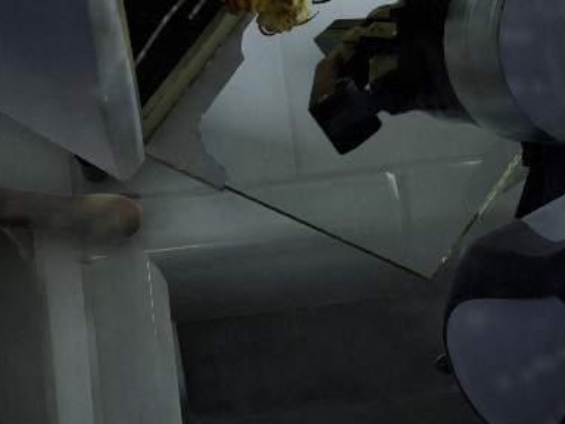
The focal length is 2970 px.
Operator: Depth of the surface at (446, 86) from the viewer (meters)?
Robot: 1.3
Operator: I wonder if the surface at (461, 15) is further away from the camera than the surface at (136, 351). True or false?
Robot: false
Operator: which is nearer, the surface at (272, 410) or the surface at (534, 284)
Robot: surface at (534, 284)
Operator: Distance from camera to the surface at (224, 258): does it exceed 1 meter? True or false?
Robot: true
